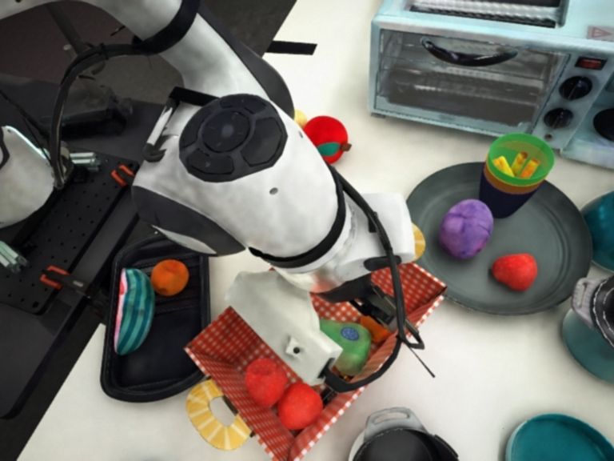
depth to the teal pot at (602,357) - 461 mm
straight-line distance the purple plush toy at (462,225) to the teal pot at (602,357) - 211 mm
the purple plush toy at (462,225) camera range - 549 mm
range to pixel (438,179) - 647 mm
camera-to-pixel (582,220) distance - 571 mm
